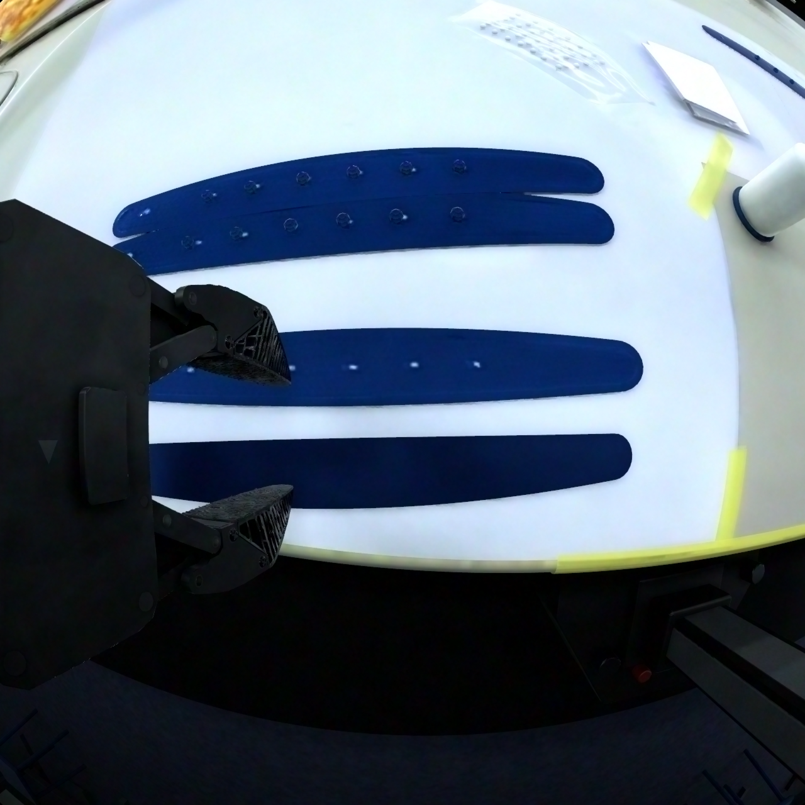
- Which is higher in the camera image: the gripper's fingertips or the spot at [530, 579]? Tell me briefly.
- In the camera image, the gripper's fingertips appear higher than the spot at [530, 579].
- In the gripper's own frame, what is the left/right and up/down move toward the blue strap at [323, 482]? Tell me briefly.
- Move the gripper 1.1 centimetres right and 2.8 centimetres down.
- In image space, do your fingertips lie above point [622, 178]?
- No.
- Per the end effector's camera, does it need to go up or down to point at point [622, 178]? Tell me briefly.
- The answer is up.
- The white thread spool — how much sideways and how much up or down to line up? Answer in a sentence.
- Move 35.5 centimetres right and 18.0 centimetres up to align with the white thread spool.
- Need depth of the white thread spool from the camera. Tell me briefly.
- Depth: 20.0 centimetres.
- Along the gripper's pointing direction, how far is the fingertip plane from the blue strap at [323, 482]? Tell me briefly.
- 2.7 centimetres.
